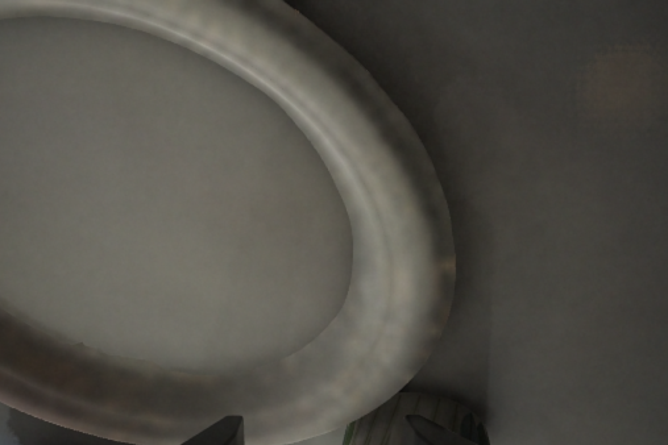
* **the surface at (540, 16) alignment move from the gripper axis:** Right: 5.3 cm; up: 9.4 cm.
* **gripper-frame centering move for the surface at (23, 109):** Left: 9.0 cm; up: 6.8 cm.
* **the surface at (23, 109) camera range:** 19.2 cm.
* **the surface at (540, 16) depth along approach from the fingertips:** 3.2 cm.
